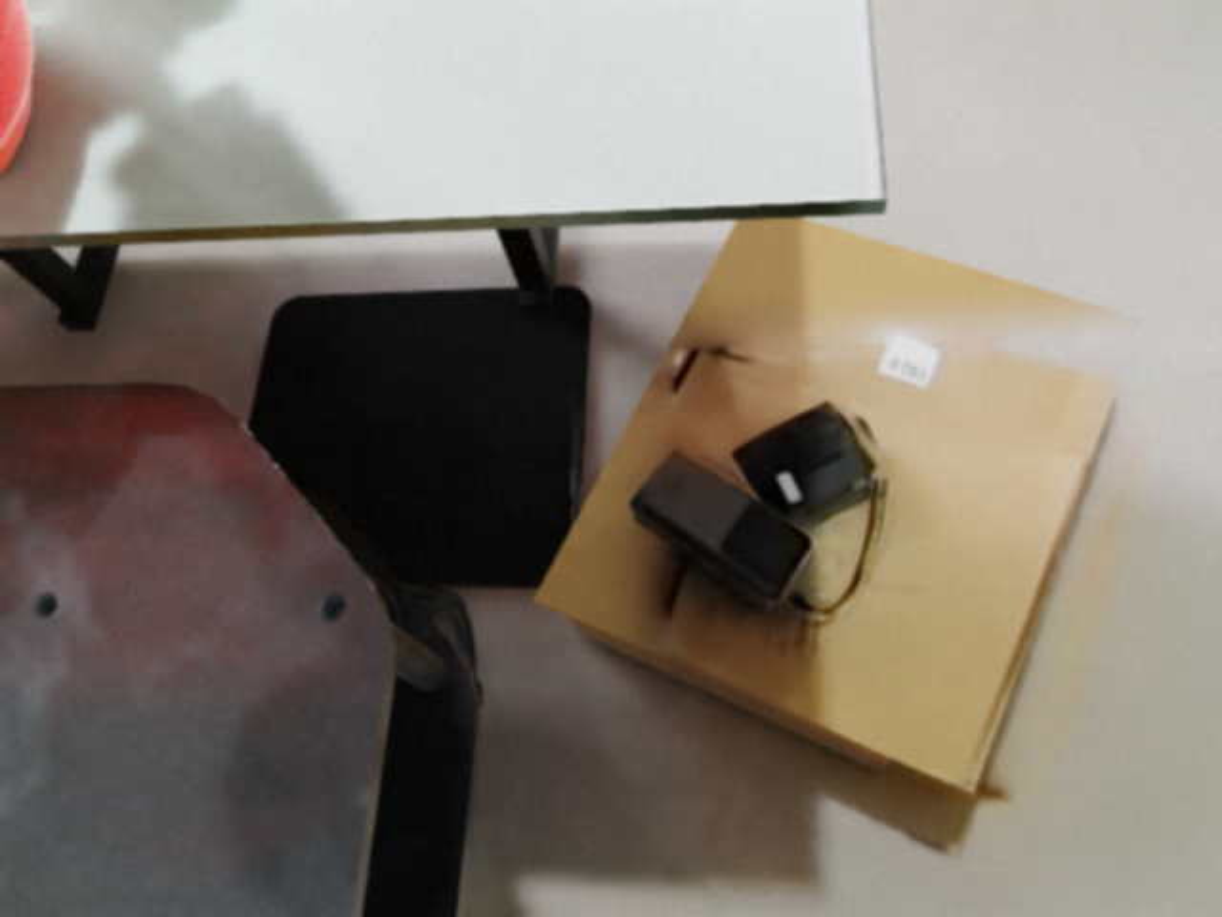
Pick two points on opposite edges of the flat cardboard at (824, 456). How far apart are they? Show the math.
True span ≈ 34.2 cm
Edge pixels: (650, 382), (1057, 556)
Apparent span = √((1057 − 650)² + (556 − 382)²) = 443 px
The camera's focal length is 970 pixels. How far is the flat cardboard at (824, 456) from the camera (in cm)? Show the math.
Distance = focal length × true span / apparent span = 970 × 34.2 / 443 = 74.9 cm
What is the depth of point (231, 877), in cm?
38.7
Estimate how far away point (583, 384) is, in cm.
92.0
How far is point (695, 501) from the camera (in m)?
0.731
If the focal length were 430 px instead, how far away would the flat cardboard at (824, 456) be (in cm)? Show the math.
Distance = focal length × true span / apparent span = 430 × 34.2 / 443 = 33.2 cm
